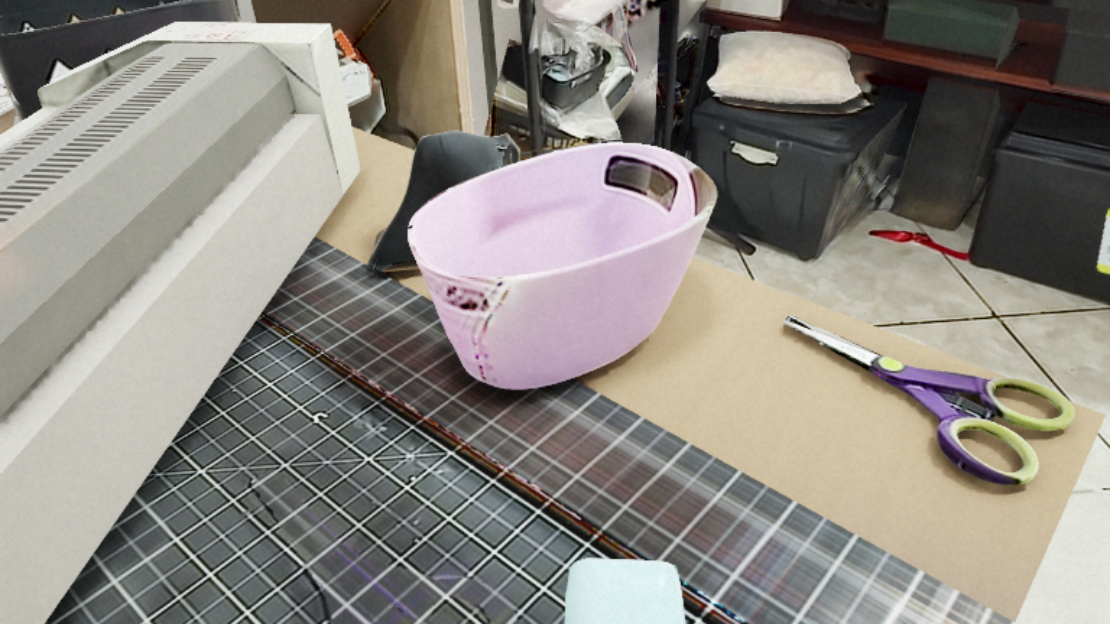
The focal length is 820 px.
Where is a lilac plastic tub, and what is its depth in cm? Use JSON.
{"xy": [604, 226], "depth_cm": 44.0}
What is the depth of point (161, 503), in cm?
33.6
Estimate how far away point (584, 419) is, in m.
0.367
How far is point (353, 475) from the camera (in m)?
0.345
